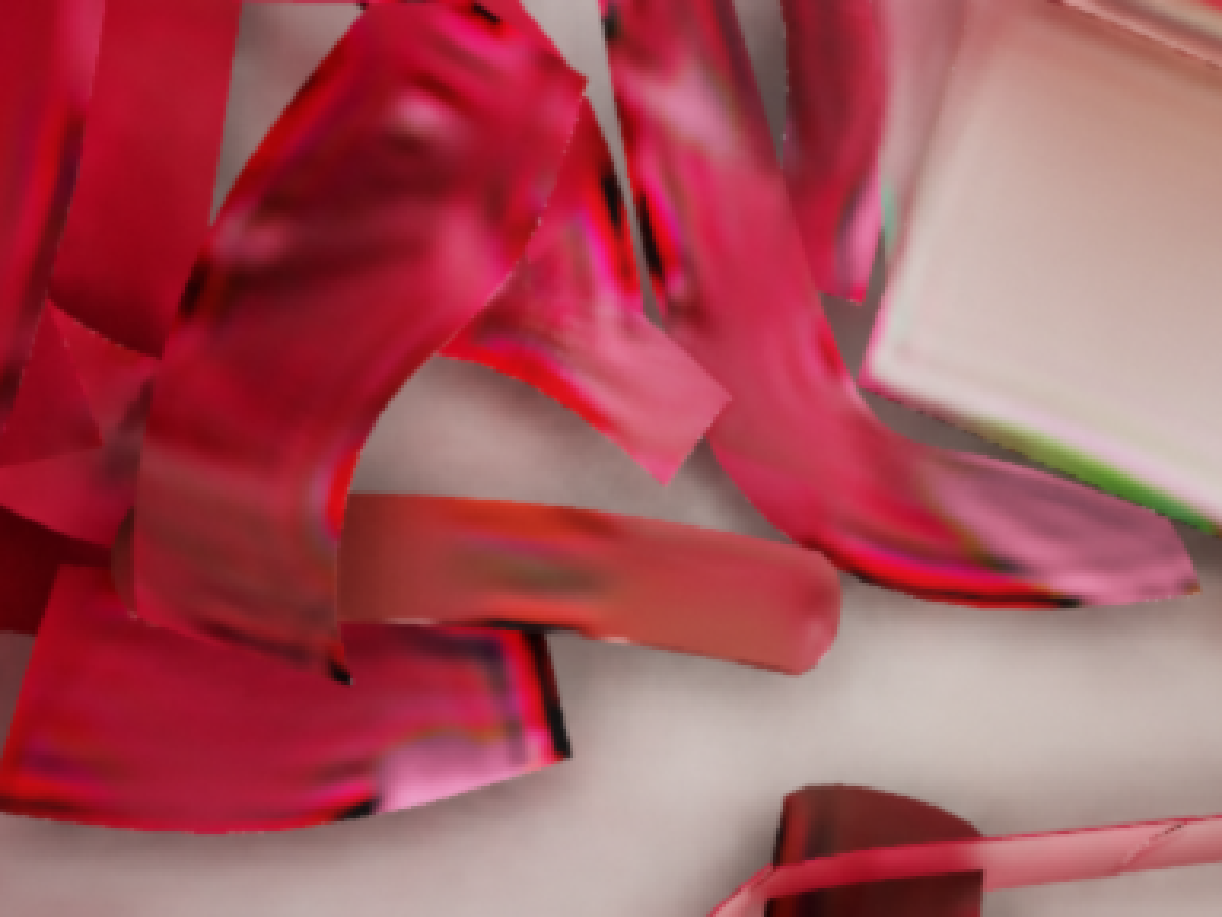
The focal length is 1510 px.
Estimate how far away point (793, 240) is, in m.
0.156
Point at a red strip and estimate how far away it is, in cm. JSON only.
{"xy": [1096, 854], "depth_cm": 13.8}
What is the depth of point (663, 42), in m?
0.157
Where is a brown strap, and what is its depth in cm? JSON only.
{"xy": [517, 555], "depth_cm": 13.7}
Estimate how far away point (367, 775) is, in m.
0.132
